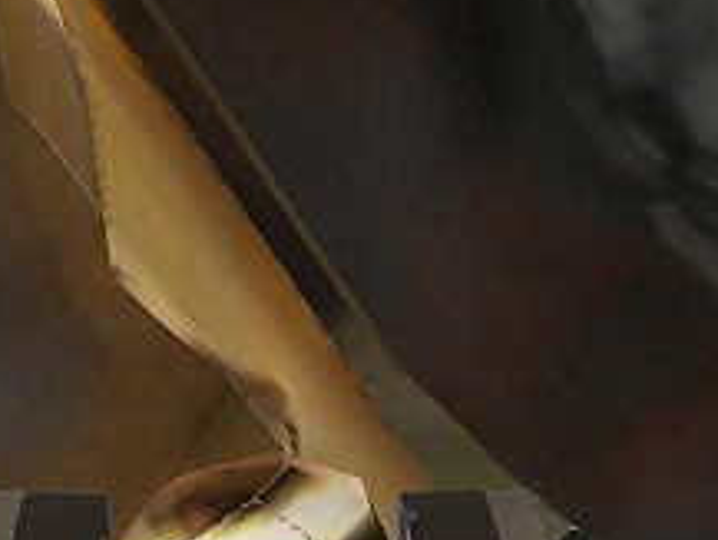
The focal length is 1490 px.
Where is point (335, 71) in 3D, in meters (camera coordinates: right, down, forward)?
(-0.004, -0.034, 0.260)

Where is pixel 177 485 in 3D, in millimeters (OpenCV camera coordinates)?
(-20, 24, 162)

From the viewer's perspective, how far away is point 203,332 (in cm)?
24.8

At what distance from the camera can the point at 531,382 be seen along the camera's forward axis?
311mm

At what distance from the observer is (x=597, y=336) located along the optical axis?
0.331 meters

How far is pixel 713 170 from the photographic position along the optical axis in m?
0.345

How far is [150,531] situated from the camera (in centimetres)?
16.1

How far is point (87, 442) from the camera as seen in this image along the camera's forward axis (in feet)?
1.172

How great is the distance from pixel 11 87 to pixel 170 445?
10.2 centimetres

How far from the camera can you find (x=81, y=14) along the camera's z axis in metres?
0.225

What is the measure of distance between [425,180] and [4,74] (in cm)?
9.5

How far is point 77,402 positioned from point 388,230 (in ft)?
0.358

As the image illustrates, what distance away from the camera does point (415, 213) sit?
0.944ft

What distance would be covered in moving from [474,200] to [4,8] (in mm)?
103

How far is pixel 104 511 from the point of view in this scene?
0.527 feet

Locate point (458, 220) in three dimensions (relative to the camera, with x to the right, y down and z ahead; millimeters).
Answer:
(20, -10, 301)
